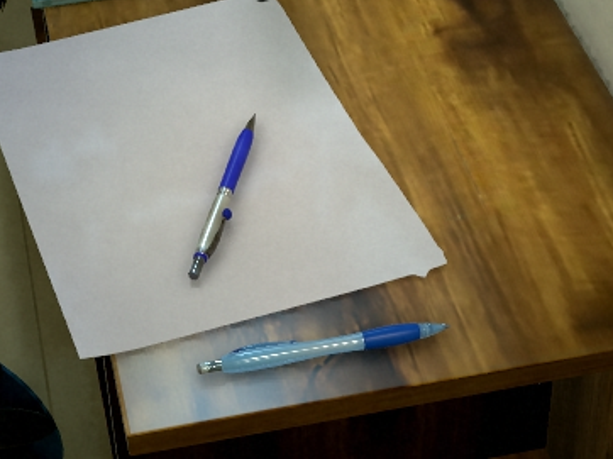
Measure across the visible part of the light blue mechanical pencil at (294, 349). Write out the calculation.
True span ~ 10.8 cm
Edge pixels: (222, 362), (419, 328)
Span in pixels = sqrt((419 - 222)**2 + (362 - 328)**2) = 200 px
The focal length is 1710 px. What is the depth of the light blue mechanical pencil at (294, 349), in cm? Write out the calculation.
Distance from the camera = focal length * true span / span in pixels = 1710 * 10.8 / 200 = 92.3 cm
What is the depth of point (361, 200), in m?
1.012
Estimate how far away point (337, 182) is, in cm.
102.6
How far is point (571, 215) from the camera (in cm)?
99.9
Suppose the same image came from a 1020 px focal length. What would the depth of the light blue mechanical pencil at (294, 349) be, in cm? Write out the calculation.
Distance from the camera = focal length * true span / span in pixels = 1020 * 10.8 / 200 = 55.1 cm
